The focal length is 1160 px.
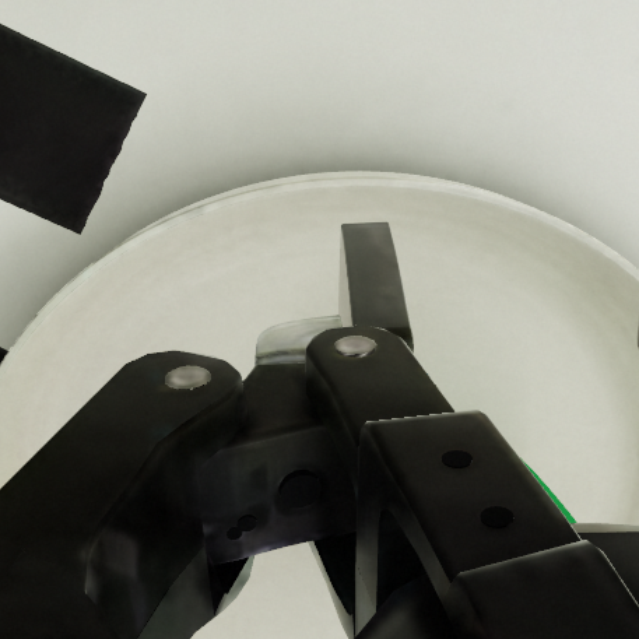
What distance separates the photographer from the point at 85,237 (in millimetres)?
359

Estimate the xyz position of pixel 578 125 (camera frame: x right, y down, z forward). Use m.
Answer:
(0.077, -0.058, 0.351)

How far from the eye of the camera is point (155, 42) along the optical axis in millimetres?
333

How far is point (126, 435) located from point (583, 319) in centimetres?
28.3

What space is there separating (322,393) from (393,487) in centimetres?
2.4

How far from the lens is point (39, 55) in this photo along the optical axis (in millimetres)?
333

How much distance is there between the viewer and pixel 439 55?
0.34m

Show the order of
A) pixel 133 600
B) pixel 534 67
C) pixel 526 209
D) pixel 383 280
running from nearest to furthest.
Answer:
pixel 133 600
pixel 383 280
pixel 526 209
pixel 534 67

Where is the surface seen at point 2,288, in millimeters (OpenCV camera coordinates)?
(-101, -10, 365)

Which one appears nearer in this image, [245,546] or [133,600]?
[133,600]

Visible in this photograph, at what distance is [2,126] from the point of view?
1.121 ft

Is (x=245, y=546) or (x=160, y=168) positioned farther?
(x=160, y=168)

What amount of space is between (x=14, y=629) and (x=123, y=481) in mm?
21

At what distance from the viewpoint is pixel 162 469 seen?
109 millimetres

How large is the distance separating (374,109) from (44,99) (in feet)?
0.32

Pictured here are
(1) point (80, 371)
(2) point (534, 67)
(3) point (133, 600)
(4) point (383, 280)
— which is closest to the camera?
(3) point (133, 600)

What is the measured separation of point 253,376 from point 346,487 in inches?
0.65

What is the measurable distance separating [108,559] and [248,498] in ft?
0.09

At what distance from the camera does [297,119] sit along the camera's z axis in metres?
0.35

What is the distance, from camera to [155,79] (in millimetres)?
338

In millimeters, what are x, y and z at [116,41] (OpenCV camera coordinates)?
(-58, -80, 333)

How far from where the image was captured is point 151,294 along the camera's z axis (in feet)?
1.19
